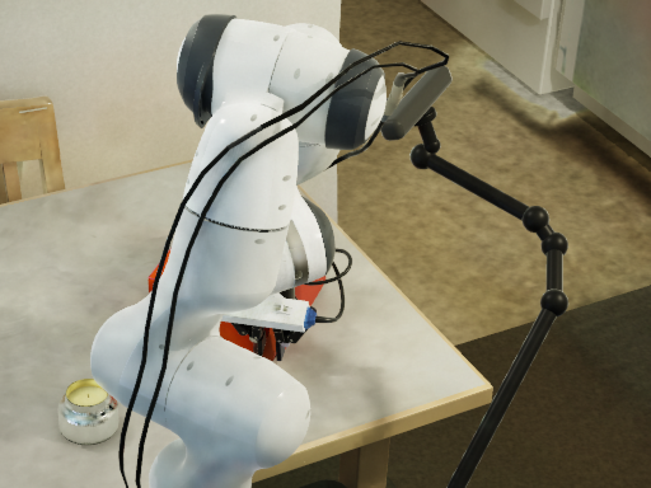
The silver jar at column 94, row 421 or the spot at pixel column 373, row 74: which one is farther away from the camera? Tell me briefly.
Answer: I think the silver jar at column 94, row 421.
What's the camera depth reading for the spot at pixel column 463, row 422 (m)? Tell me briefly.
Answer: Roughly 3.23 m from the viewpoint.
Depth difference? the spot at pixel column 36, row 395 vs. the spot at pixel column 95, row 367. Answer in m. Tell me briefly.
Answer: 0.53 m more distance.
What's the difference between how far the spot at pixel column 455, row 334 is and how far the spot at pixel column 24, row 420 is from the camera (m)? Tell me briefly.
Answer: Looks like 1.43 m.
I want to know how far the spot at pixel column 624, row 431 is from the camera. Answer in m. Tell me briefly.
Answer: Somewhere near 3.23 m.
